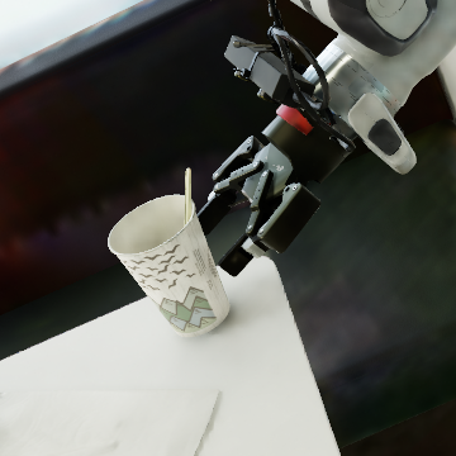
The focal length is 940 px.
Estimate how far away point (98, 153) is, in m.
1.503
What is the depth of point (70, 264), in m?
1.562
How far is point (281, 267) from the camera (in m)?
1.374
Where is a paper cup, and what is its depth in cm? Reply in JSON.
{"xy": [186, 265], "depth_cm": 84.5}
